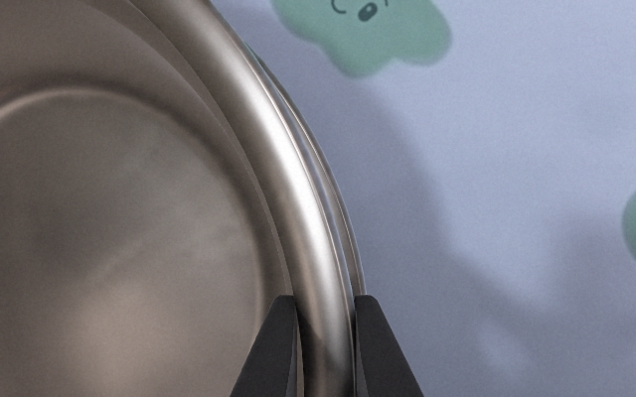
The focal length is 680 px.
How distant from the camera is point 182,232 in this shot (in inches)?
6.90

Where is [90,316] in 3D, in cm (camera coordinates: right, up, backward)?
(-6.1, -3.2, -18.4)

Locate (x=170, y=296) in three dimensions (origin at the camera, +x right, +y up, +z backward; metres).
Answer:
(-0.039, -0.026, -0.177)

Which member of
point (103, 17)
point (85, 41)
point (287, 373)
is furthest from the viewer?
point (85, 41)

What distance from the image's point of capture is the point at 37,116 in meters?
0.18

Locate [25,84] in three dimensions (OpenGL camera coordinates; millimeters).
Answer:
(-79, 31, -183)

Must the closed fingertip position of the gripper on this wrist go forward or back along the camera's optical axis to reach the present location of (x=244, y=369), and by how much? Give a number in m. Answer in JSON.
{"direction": "back", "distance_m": 0.024}

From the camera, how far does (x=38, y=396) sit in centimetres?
19.2

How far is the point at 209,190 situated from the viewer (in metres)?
0.17

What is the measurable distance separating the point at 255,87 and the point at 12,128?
0.11 metres

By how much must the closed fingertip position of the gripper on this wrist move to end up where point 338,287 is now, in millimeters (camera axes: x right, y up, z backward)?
(2, 7, 11)

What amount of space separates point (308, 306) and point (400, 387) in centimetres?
2.3

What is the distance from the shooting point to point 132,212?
17.9 centimetres

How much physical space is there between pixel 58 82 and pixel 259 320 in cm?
8.3

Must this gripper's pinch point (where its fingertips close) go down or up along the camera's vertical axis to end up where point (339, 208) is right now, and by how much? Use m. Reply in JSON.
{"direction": "up", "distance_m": 0.018}

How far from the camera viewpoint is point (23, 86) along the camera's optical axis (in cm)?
18.3

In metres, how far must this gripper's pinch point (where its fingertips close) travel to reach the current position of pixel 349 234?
0.03

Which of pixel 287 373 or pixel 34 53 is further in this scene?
pixel 34 53

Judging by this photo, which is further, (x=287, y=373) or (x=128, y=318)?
(x=128, y=318)

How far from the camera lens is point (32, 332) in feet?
0.62

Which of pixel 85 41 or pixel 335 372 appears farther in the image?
pixel 85 41

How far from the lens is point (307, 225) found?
4.00 inches

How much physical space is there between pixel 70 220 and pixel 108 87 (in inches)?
1.48

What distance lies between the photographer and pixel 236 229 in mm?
172

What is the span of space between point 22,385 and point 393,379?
14.5cm

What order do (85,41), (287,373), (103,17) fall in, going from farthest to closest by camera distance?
(85,41) > (103,17) > (287,373)

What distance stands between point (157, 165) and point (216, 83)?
7.7cm
